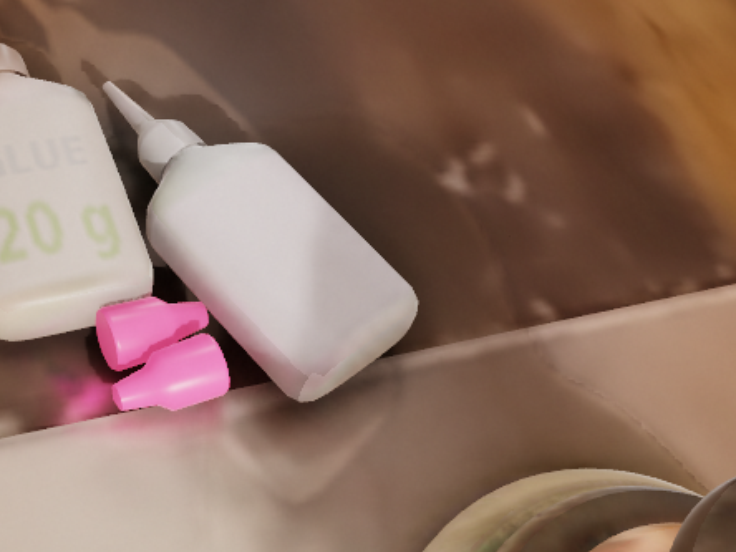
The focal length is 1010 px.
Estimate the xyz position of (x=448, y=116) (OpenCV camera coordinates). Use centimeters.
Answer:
(2.4, -4.8, 30.6)

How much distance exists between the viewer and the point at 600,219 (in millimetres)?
298

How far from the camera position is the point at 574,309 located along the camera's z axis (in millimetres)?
276

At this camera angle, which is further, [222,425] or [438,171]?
[438,171]

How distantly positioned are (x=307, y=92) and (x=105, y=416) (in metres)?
0.12

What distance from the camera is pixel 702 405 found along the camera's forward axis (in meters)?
0.27

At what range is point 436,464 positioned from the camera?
0.24 m

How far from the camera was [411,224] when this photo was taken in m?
0.28

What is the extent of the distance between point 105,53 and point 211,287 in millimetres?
93

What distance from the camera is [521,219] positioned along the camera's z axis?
0.950 ft

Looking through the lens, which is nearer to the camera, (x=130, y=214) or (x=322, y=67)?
(x=130, y=214)

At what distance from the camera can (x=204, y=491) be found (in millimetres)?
218

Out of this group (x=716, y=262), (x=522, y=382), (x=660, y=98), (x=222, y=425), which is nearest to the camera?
(x=222, y=425)

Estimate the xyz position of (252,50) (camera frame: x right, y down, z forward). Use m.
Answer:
(-0.034, -0.067, 0.300)

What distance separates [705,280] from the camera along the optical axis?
29.4 centimetres

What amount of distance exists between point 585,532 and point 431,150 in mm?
129

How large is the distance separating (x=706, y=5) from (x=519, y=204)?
0.442 ft
